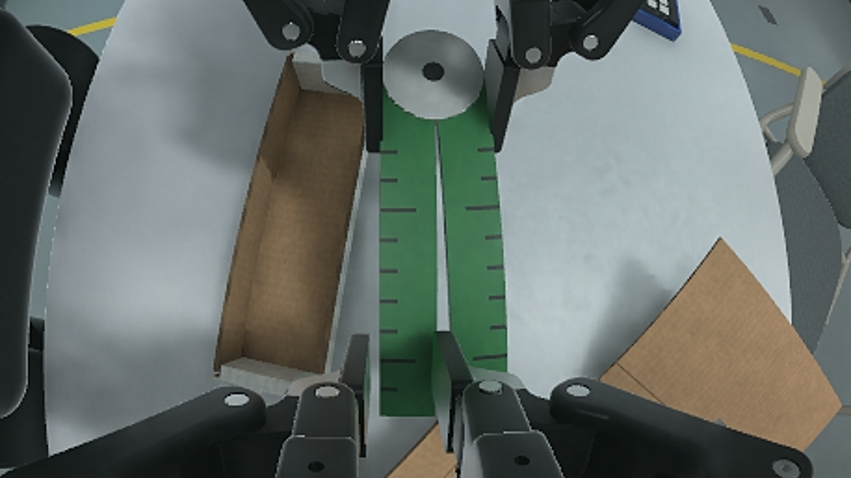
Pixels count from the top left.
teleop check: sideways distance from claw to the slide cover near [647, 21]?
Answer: 21.9 centimetres to the right.
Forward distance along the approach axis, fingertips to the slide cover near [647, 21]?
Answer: 16.0 centimetres.
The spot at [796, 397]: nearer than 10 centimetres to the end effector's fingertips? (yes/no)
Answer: No.
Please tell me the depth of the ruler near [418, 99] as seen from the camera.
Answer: 13.7 centimetres.
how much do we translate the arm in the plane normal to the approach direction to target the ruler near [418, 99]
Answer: 0.6 centimetres to the right, 8.6 centimetres up.
